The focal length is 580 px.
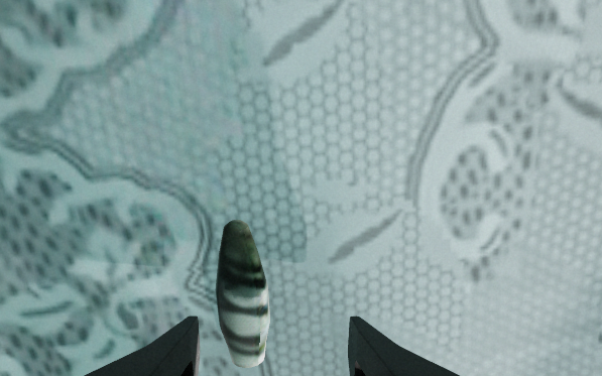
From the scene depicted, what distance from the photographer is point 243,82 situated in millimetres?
177

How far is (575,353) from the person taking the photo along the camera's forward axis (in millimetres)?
224

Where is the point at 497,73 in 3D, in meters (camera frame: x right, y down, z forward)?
(0.060, -0.035, 0.182)

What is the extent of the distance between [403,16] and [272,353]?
0.127 metres

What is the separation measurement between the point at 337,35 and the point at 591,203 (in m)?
0.105

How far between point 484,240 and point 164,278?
11.3 centimetres

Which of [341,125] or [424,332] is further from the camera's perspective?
[424,332]

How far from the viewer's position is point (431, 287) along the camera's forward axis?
20.9cm

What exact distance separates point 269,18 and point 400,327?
0.120 m

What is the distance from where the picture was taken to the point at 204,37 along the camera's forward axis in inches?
6.76

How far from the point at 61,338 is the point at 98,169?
69 millimetres

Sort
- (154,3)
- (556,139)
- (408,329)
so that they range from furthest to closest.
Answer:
(408,329) > (556,139) > (154,3)

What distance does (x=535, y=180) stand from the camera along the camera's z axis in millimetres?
196

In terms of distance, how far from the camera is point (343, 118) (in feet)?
0.602

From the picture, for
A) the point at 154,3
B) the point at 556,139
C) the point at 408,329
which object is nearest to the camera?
the point at 154,3

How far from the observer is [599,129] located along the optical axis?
19.1 cm

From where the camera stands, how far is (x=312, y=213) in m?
0.195

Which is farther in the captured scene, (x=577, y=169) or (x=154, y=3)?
(x=577, y=169)

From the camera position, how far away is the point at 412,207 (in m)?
0.197

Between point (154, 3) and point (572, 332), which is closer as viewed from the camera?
point (154, 3)

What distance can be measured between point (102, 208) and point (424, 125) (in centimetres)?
10.8

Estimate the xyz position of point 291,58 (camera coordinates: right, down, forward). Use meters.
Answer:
(-0.003, -0.039, 0.176)

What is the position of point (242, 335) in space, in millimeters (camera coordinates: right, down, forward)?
(-19, 49, 189)
